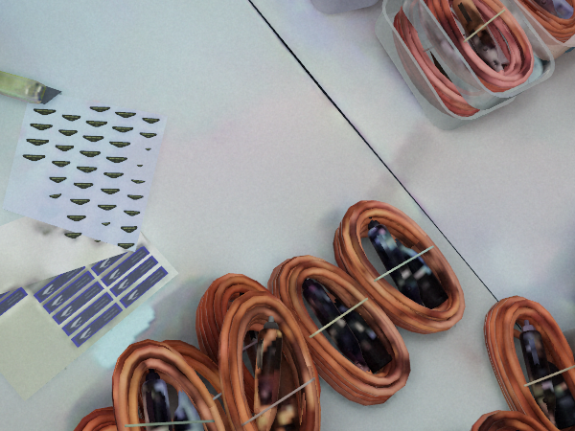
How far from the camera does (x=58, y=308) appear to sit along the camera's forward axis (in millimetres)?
606

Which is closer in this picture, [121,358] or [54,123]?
[121,358]

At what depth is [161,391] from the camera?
538 mm

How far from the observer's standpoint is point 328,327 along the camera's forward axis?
2.112ft

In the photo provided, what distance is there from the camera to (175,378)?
0.539m

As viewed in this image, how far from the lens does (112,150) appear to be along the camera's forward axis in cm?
67.5

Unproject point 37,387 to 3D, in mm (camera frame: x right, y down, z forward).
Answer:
(-211, 146, 577)

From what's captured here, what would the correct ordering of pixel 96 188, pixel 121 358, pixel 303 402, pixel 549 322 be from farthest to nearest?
pixel 549 322 > pixel 96 188 > pixel 303 402 > pixel 121 358

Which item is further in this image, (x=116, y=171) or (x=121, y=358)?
(x=116, y=171)

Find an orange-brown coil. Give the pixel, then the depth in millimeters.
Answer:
(420, 306), 661 millimeters

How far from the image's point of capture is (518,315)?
69.8cm

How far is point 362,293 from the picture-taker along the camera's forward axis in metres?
0.656

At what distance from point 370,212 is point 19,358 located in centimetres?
34.6

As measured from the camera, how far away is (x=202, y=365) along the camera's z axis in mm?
589

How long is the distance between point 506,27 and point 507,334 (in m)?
0.325

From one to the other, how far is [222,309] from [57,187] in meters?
0.195

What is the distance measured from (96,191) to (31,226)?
6.9 cm

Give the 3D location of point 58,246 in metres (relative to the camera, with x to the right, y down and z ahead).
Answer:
(-0.207, 0.028, 0.626)
